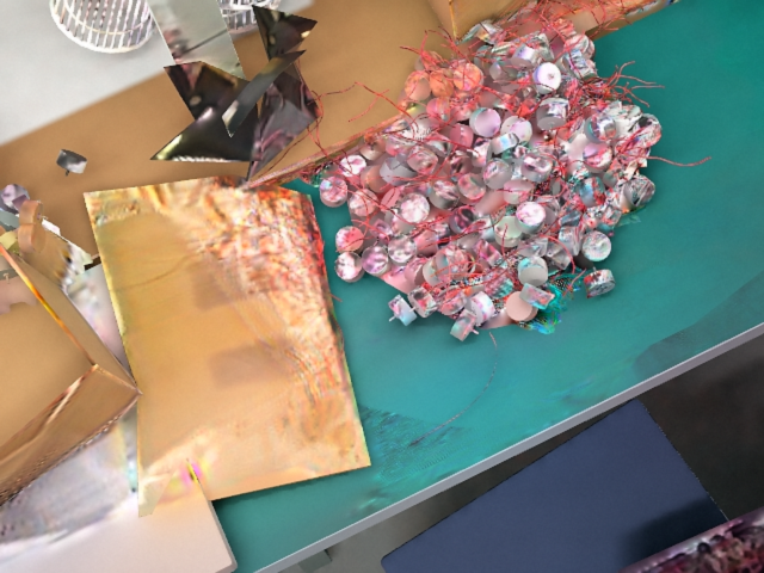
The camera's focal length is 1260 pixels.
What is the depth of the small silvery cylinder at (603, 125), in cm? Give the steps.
Actual span: about 2.7 cm
Endpoints: (585, 135), (614, 120)
Span in the image = sqrt((614 - 585)^2 + (135 - 120)^2) = 33 px
Distance = focal length * actual span / span in the image = 1260 * 2.7 / 33 = 103.1 cm
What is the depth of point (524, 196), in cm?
104.0
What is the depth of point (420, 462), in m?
1.018
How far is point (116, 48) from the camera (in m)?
1.128
